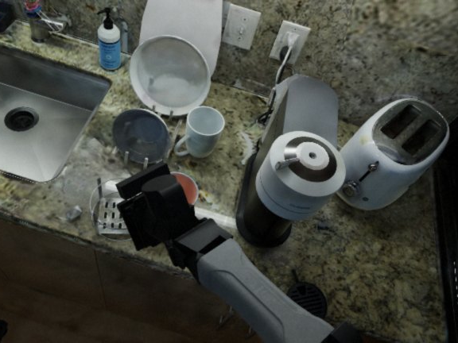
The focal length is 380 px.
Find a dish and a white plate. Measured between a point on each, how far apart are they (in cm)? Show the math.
Dish: at (128, 130), depth ≈ 94.3 cm
White plate: at (158, 73), depth ≈ 101.0 cm
Offset in the image plane ≈ 17.2 cm
Depth offset = 101.0 - 94.3 = 6.7 cm
Total distance = sqrt(offset in the image plane^2 + depth offset^2) = sqrt(17.2^2 + 6.7^2) = 18.5 cm
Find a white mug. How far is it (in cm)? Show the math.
Location: (211, 122)
Opposite edges: (191, 155), (211, 107)
Apparent size = sqrt((211 - 191)^2 + (155 - 107)^2) = 52 px
Real size ≈ 13.5 cm
Depth = focal length * real size / apparent size = 380 * 13.5 / 52 = 98.7 cm
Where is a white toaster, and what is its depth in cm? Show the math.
Location: (401, 127)
Opposite edges: (343, 200), (434, 108)
Apparent size = sqrt((434 - 343)^2 + (200 - 108)^2) = 129 px
Real size ≈ 32.2 cm
Depth = focal length * real size / apparent size = 380 * 32.2 / 129 = 94.9 cm
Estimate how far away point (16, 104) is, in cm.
119.3
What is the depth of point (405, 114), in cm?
98.5
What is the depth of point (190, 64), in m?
0.981
